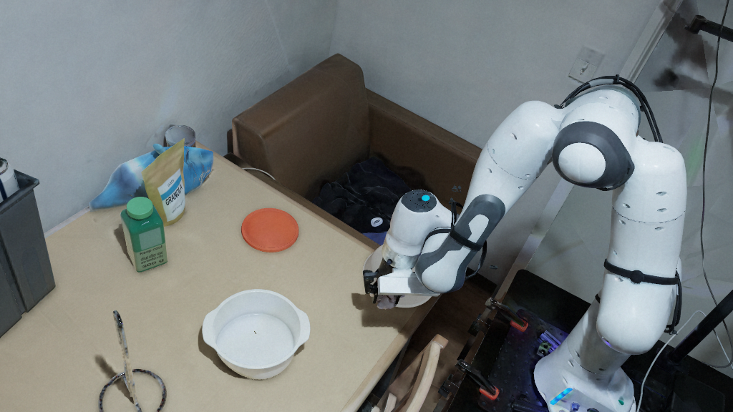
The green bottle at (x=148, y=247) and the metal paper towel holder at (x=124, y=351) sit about 0.38 metres from each other.
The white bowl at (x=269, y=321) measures 0.21 metres across.
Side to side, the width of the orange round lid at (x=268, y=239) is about 0.16 metres.
